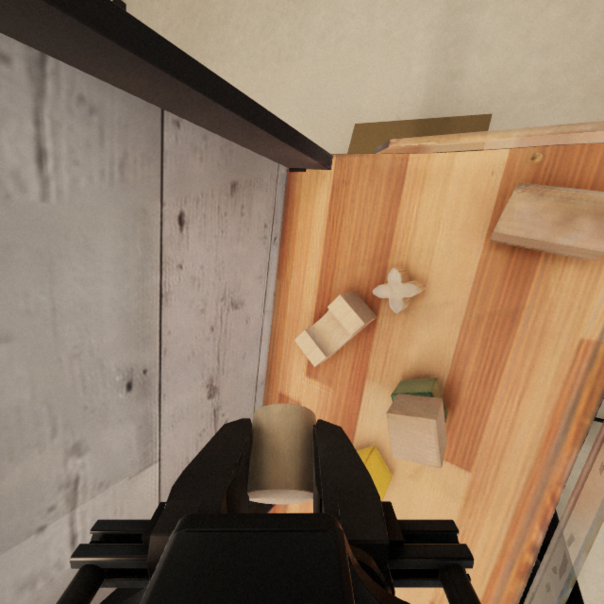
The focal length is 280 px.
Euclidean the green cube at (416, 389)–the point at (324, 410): 10 centimeters
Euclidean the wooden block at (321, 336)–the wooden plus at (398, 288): 8 centimeters
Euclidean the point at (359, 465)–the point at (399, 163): 20 centimeters
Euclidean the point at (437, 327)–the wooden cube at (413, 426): 8 centimeters
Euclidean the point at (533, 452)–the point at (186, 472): 22 centimeters
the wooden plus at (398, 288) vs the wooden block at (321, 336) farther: the wooden block
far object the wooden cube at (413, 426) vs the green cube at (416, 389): the green cube
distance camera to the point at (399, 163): 20 centimeters
